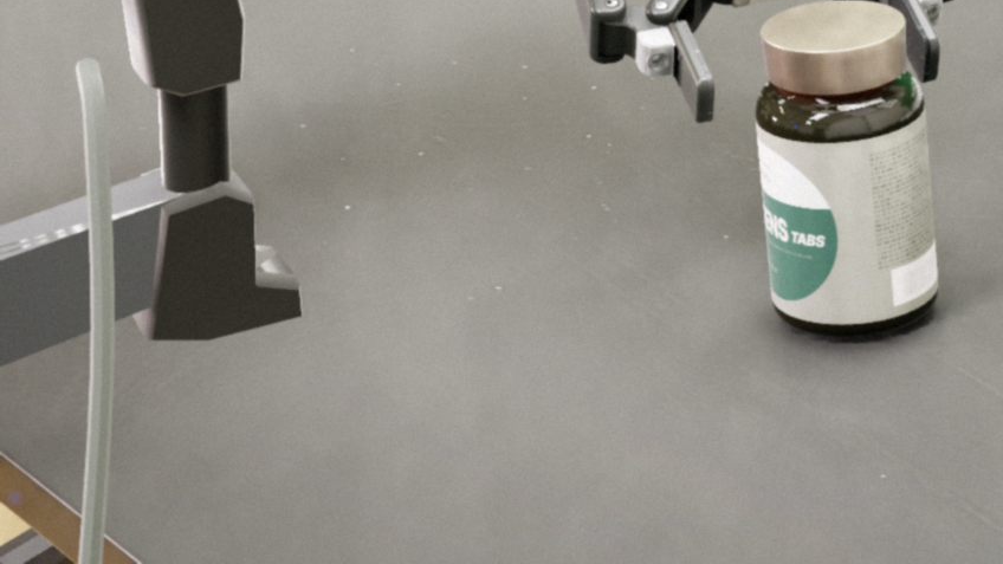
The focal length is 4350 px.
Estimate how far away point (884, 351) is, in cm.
162.2
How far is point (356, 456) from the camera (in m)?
1.58
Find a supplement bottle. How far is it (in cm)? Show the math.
Location: (879, 234)
Edges: (838, 94), (857, 336)
Size in the image = √((857 − 838)² + (336 − 94)²) = 243 px
True size ≈ 9.4 cm
Depth = focal length × true size / size in the image = 4350 × 9.4 / 243 = 168.3 cm
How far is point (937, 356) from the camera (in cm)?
161.4
